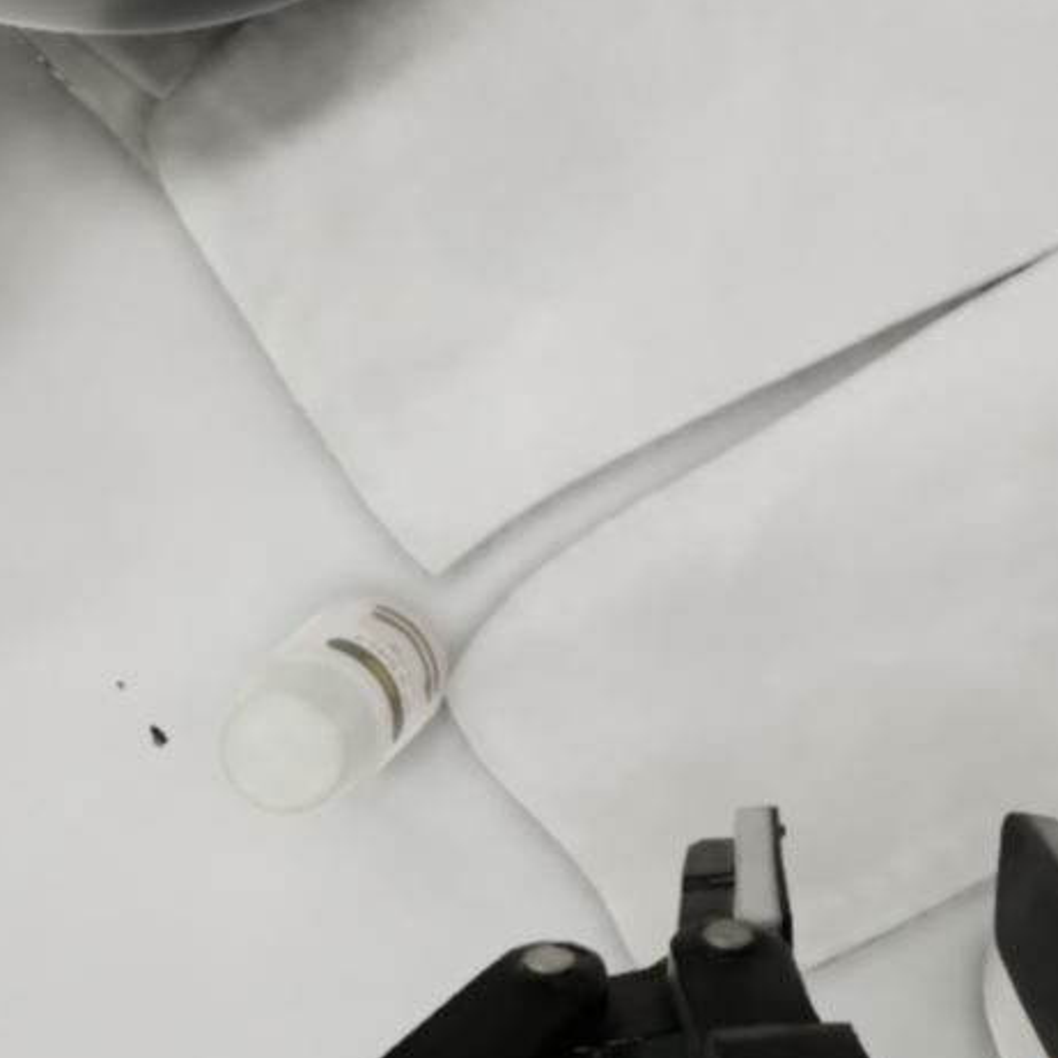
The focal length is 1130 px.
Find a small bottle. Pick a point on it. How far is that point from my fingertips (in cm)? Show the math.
Where the fingertips would meet: pixel (885, 872), depth ≈ 16.4 cm
Small bottle: pixel (375, 634), depth ≈ 28.7 cm
Ahead = object depth - fingertip depth = 28.7 - 16.4 = 12.3 cm
Right of the fingertips ≈ -10.9 cm
Down from the fingertips ≈ -3.3 cm
Straight-line distance = √(ahead² + right² + down²) = √(12.3² + (-10.9)² + (-3.3)²) = 16.8 cm
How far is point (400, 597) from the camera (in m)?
0.314
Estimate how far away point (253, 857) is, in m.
0.335
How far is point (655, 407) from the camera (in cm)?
29.1
